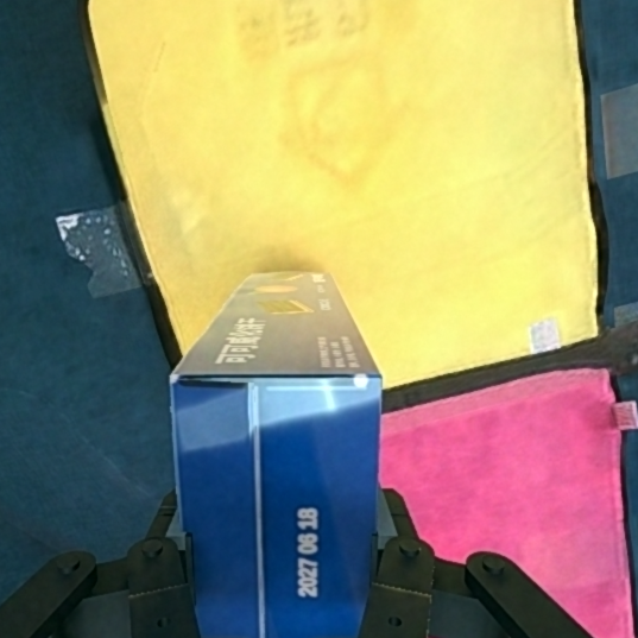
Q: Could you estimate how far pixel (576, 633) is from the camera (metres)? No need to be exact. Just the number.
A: 0.10
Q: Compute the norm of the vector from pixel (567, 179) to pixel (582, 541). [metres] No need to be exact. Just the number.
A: 0.27
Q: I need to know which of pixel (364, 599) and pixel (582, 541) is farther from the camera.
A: pixel (582, 541)
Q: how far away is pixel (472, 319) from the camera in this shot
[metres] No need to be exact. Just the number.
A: 0.37
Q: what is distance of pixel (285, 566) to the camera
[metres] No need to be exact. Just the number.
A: 0.13
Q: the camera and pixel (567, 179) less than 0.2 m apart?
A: nope
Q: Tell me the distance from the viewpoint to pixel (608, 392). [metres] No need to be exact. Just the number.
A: 0.39
